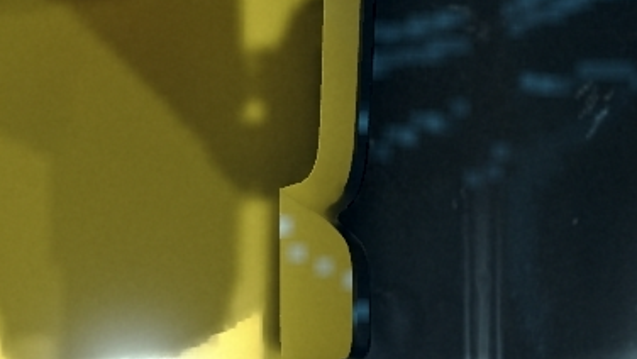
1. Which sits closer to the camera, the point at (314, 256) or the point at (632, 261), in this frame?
the point at (314, 256)
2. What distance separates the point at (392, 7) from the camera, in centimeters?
~12.3 centimeters
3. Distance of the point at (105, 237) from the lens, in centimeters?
~12.5 centimeters
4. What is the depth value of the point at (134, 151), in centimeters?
~12.5 centimeters
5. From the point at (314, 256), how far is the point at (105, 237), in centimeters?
~5.0 centimeters
